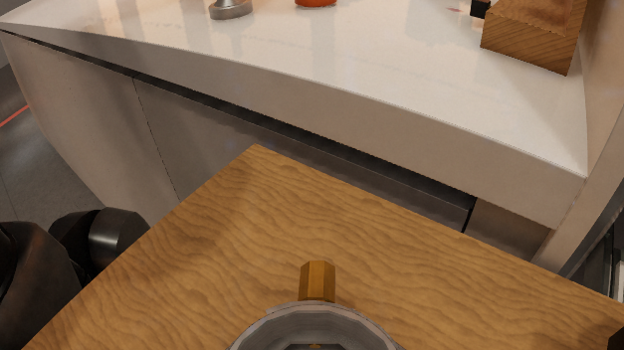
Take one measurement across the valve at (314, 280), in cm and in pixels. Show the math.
True size ≈ 1.4 cm
Opposite edges: (299, 280), (335, 282)
Size in pixels = √((335 - 299)² + (282 - 280)²) = 36 px
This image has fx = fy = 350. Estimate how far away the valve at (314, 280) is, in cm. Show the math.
Depth = focal length · true size / size in pixels = 350 · 1.4 / 36 = 13.6 cm
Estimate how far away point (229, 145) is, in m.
0.325
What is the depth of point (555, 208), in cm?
15.3
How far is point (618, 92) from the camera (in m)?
0.115
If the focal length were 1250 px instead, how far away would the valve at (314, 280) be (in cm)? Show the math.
Depth = focal length · true size / size in pixels = 1250 · 1.4 / 36 = 48.6 cm
